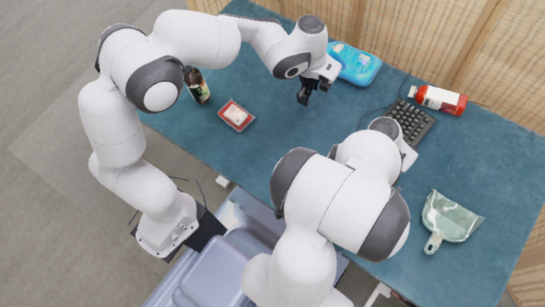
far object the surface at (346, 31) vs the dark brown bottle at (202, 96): the surface at (346, 31)
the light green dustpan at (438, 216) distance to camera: 112.9 centimetres
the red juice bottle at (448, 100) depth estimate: 125.6 centimetres
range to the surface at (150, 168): 91.0 centimetres
